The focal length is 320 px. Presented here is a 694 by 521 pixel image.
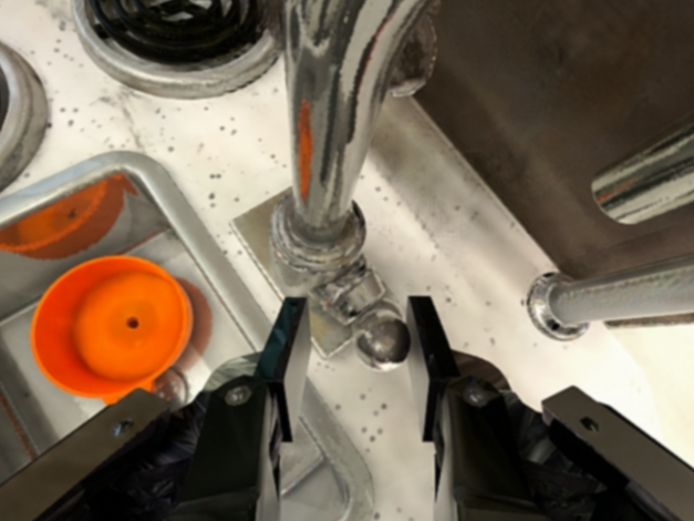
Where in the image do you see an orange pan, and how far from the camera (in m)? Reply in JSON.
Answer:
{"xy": [100, 341], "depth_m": 0.226}

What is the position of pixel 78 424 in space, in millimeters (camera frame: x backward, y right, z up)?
(-214, -175, -107)

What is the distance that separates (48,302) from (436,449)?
0.248 metres

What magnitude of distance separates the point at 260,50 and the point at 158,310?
0.194 meters

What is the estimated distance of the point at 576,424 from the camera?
5.5 centimetres

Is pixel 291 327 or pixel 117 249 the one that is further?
pixel 117 249

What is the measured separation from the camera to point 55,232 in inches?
7.81

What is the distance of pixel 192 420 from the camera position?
0.065 m

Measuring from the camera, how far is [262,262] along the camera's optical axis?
6.70 inches

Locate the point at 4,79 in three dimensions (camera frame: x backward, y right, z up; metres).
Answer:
(-0.194, -0.198, 0.105)

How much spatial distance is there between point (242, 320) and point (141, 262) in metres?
0.095

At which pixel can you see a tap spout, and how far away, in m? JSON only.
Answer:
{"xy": [363, 43], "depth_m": 0.040}

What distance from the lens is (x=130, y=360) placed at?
22.5 cm

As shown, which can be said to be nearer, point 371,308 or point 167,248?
point 371,308

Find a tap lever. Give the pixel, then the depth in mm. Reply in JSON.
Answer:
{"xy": [372, 328], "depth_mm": 87}

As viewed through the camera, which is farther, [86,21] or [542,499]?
[86,21]

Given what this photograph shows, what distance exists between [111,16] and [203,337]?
22.1 centimetres

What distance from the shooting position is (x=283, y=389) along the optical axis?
72 mm

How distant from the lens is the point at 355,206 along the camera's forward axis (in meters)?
0.125

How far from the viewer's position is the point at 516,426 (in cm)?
6.2
